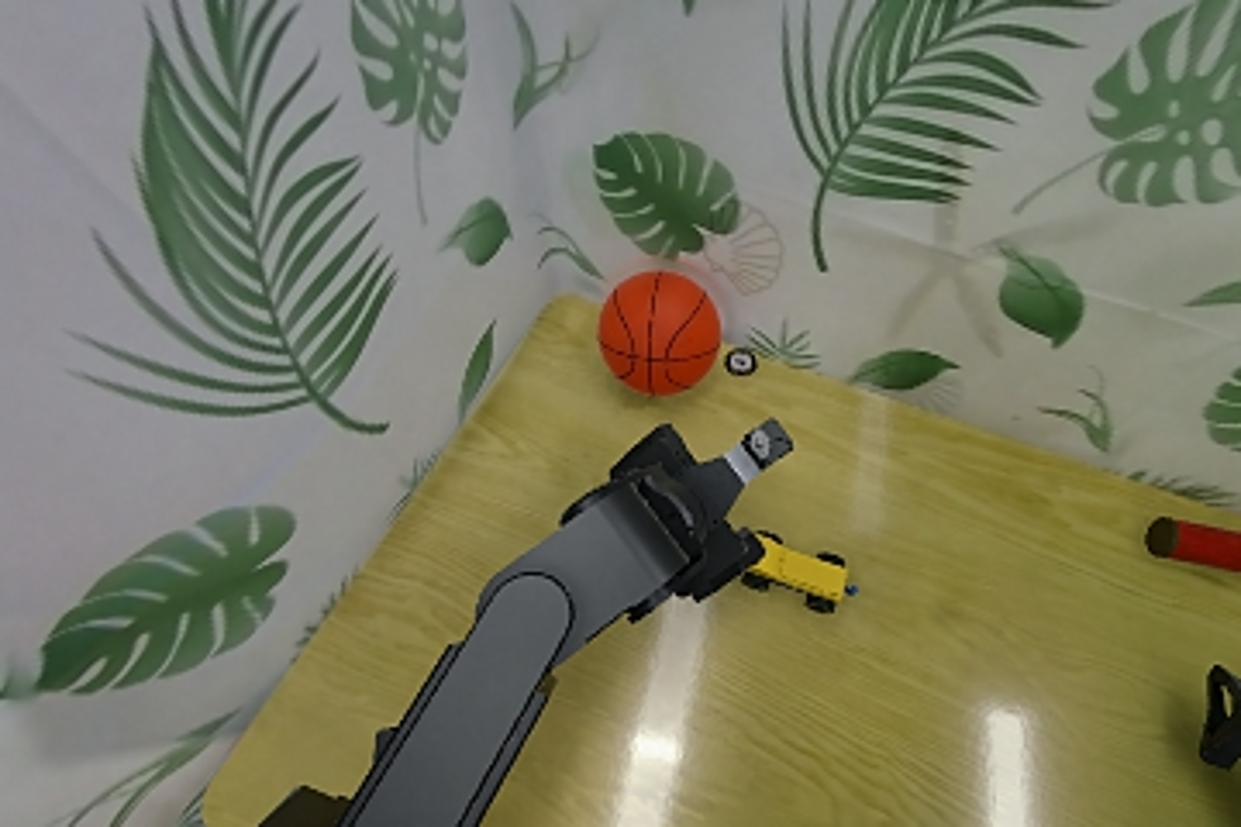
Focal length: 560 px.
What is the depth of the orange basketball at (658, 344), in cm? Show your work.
Actual span ~ 12.3 cm
Edge pixels: (658, 269), (658, 395)
Apparent span = 395 - 269 = 126 px
Depth = focal length * actual span / apparent span = 560 * 12.3 / 126 = 54.7 cm
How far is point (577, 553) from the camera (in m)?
0.298
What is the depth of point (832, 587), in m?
0.510
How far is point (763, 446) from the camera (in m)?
0.352
